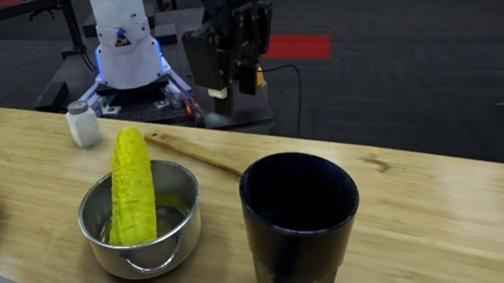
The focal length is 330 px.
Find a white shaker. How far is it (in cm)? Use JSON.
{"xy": [88, 124], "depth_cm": 51.6}
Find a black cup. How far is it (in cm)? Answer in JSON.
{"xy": [292, 221], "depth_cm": 27.8}
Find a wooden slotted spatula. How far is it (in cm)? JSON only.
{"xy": [207, 153], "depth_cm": 46.3}
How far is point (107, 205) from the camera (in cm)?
37.9
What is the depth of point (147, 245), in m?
0.284
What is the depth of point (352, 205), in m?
0.219
